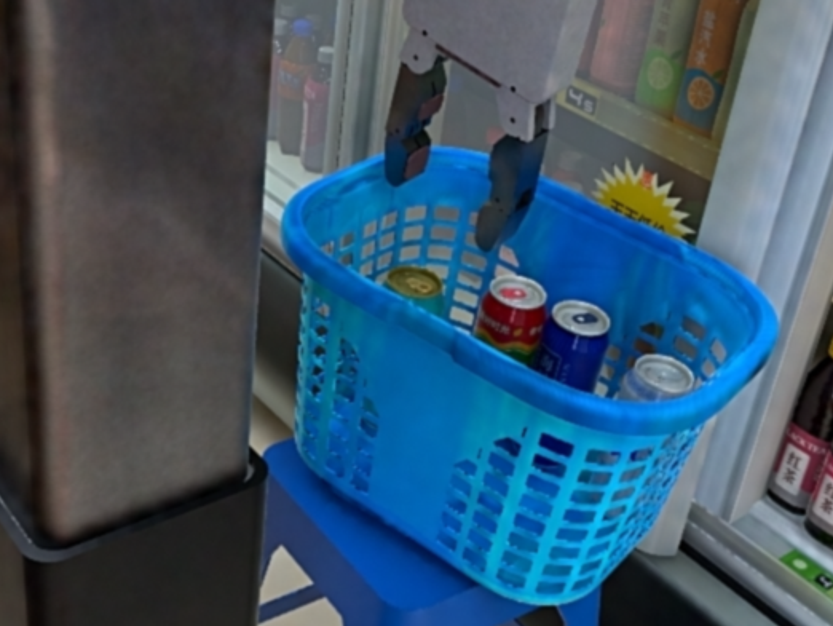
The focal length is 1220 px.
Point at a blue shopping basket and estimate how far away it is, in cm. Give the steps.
Position in the image: (479, 400)
Edge pixels: (281, 223), (679, 471)
Apparent span = sqrt((679 - 281)^2 + (471 - 223)^2) = 469 px
Real span: about 40.1 cm
Distance from the camera = focal length * real span / apparent span = 1220 * 40.1 / 469 = 104.3 cm
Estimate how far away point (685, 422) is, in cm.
91.5
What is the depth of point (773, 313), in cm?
105.4
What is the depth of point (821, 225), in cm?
109.6
